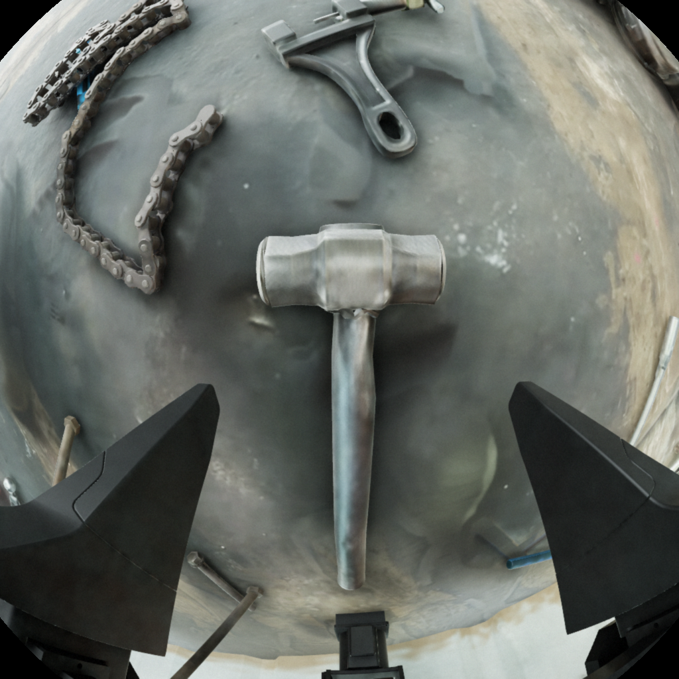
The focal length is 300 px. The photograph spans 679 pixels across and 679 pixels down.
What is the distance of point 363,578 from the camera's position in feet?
0.69

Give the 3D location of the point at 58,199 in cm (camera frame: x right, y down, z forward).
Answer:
(-20.1, -10.0, 13.3)

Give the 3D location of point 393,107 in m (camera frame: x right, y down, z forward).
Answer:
(0.030, -0.127, 0.130)

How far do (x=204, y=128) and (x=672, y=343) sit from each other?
0.42 metres

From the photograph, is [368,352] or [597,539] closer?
[597,539]

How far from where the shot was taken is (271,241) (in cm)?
13.2

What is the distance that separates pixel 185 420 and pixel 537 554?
1.246 feet

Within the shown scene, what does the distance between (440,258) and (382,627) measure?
389 millimetres

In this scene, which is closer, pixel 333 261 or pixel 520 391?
pixel 520 391

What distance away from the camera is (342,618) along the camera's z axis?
0.825ft

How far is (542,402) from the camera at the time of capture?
64 mm

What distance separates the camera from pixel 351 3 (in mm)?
100

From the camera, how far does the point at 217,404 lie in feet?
0.26

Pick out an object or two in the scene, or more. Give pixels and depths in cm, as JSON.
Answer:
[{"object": "steel hammer", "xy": [363, 254], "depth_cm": 12.7}, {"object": "rusty chain", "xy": [159, 202], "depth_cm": 13.9}, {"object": "steel rod", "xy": [672, 327], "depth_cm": 16.2}, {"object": "long bolt", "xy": [199, 561], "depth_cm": 22.1}]

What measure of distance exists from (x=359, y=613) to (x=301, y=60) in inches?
20.01

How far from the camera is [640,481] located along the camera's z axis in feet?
0.11

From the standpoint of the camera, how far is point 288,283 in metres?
0.13

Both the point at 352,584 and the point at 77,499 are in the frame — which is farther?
the point at 352,584
